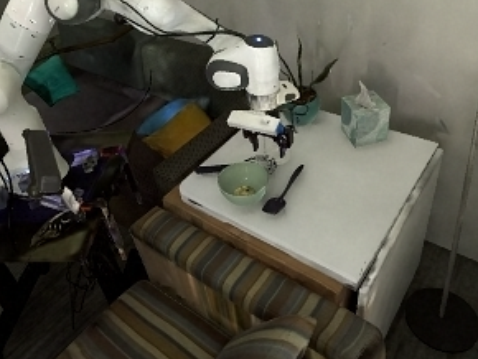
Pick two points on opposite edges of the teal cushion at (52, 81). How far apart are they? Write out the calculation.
Physical span ≈ 22.1 cm
Edge pixels: (34, 93), (69, 72)
Apparent span = √((69 − 34)² + (93 − 72)²) = 41 px
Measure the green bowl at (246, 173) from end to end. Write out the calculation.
Physical span ≈ 14.9 cm
Edge pixels: (217, 183), (268, 183)
Apparent span = 268 − 217 = 51 px
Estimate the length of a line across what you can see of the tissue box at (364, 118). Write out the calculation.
Physical span ≈ 15.5 cm
Edge pixels: (341, 123), (388, 114)
Apparent span = √((388 − 341)² + (123 − 114)²) = 48 px
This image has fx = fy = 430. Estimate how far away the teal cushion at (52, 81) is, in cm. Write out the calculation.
Depth = focal length × physical span / apparent span = 430 × 22.1 / 41 = 231.8 cm
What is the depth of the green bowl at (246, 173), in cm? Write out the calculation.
Depth = focal length × physical span / apparent span = 430 × 14.9 / 51 = 125.6 cm
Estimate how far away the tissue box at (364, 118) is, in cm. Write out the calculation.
Depth = focal length × physical span / apparent span = 430 × 15.5 / 48 = 138.9 cm
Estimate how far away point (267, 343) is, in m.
0.875
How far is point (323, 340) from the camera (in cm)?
95.9
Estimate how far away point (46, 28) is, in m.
1.059
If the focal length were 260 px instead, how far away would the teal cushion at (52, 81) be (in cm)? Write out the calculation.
Depth = focal length × physical span / apparent span = 260 × 22.1 / 41 = 140.1 cm
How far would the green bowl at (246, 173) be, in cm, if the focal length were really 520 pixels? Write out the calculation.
Depth = focal length × physical span / apparent span = 520 × 14.9 / 51 = 151.9 cm
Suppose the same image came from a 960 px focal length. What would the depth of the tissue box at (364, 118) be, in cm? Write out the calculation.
Depth = focal length × physical span / apparent span = 960 × 15.5 / 48 = 310.0 cm
